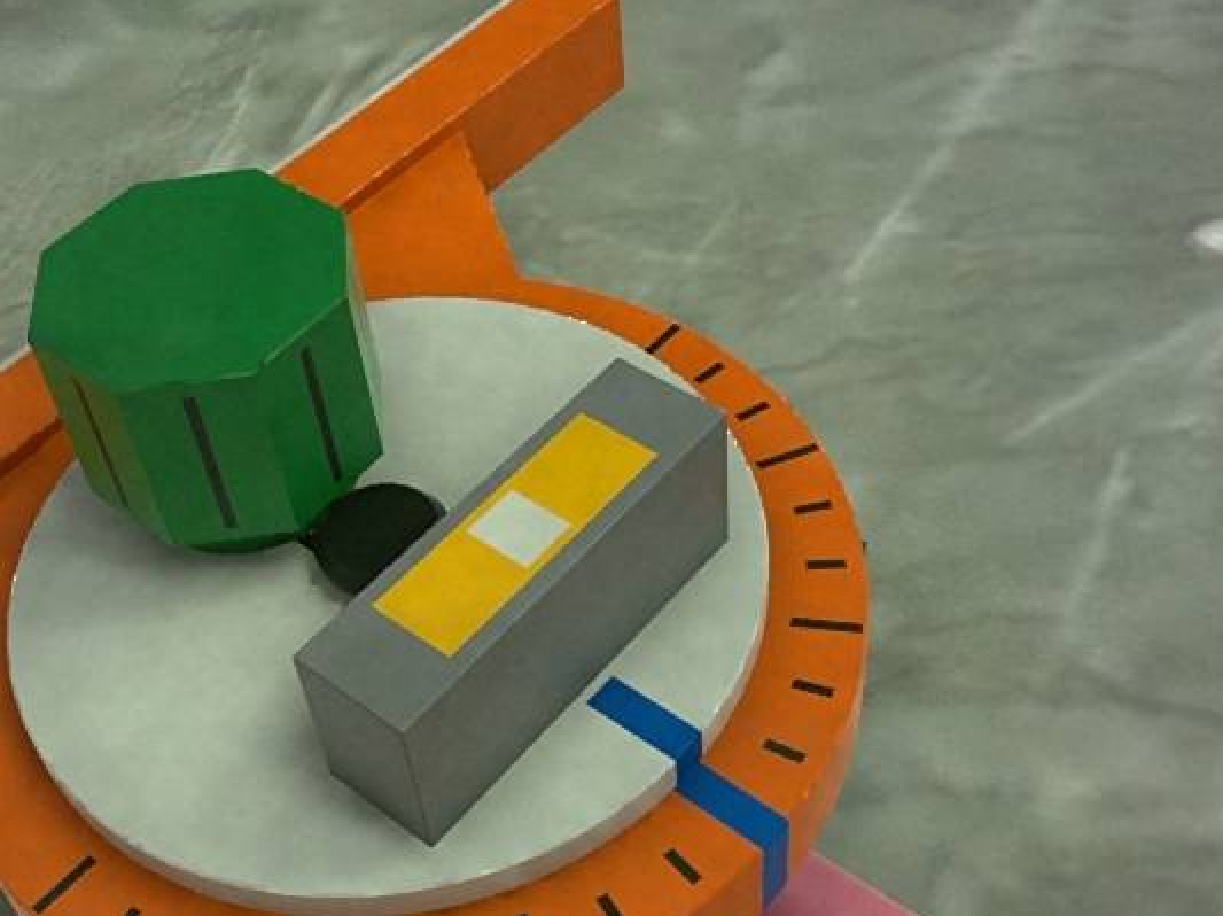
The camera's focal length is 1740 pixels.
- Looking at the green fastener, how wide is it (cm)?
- 3.1 cm
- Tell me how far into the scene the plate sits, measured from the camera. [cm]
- 15.8 cm
